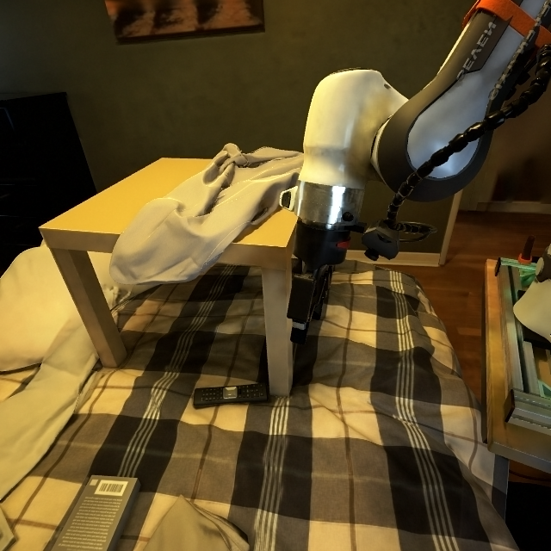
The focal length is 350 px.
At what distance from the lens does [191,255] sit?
65.4 centimetres

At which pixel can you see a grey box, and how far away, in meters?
(95, 510), 0.648 meters

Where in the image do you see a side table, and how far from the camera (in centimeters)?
[104,227], 73.5 centimeters

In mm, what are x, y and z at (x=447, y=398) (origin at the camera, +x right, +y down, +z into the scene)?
(400, 285, 804)

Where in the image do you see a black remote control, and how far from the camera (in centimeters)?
(207, 393), 86.4 centimeters

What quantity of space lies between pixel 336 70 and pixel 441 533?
2149mm

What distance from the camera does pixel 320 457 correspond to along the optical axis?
0.72 metres

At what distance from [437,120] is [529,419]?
49.8cm

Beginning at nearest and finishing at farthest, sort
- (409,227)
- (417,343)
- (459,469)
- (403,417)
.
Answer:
(409,227) → (459,469) → (403,417) → (417,343)

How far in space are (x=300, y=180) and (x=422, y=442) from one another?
0.63 metres

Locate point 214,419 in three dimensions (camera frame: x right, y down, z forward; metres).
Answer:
(-0.143, 0.339, 0.812)

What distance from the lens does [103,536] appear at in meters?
0.61

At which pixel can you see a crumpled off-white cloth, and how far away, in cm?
(168, 234), 66.5 cm

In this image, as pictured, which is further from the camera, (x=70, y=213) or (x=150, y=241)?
(x=70, y=213)

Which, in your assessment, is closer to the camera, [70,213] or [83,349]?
[70,213]

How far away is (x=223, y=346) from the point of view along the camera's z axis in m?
1.00

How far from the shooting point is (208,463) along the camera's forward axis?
727mm

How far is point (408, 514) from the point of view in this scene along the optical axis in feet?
2.08

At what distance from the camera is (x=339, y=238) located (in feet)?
1.46

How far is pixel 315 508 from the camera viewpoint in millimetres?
655

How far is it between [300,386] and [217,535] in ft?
1.26
